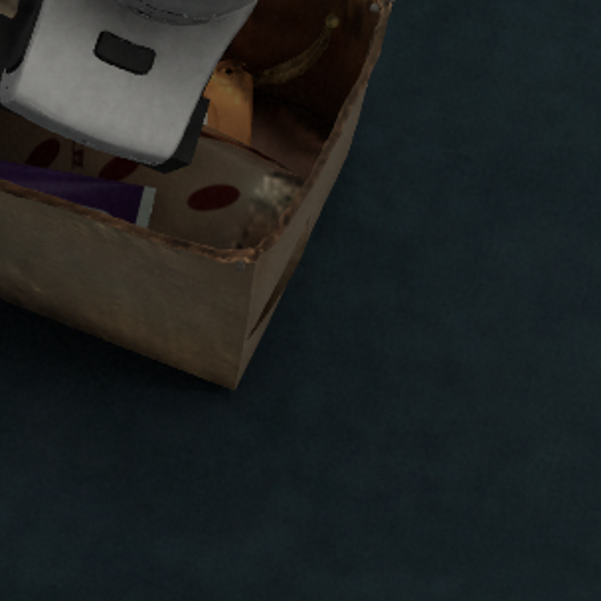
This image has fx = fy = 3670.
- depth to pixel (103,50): 1.26 m
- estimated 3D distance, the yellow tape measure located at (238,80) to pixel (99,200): 0.08 m
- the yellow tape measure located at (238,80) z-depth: 1.51 m
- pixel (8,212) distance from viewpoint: 1.41 m
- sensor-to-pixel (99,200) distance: 1.47 m
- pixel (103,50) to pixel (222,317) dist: 0.20 m
